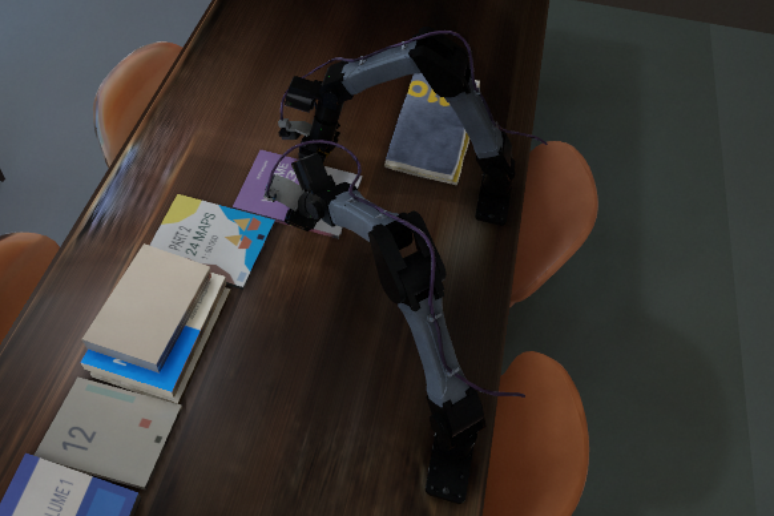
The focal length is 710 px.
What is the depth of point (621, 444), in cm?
204.0
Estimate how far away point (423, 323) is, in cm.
115.8
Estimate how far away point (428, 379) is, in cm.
121.0
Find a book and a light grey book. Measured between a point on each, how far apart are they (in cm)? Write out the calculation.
Book: at (198, 355), depth ≈ 139.9 cm
Light grey book: at (95, 424), depth ≈ 131.4 cm
Gap in the image plane ≈ 20.8 cm
Depth gap = 139.9 − 131.4 = 8.5 cm
Straight-line distance = √(gap in the image plane² + depth gap²) = √(20.8² + 8.5²) = 22.5 cm
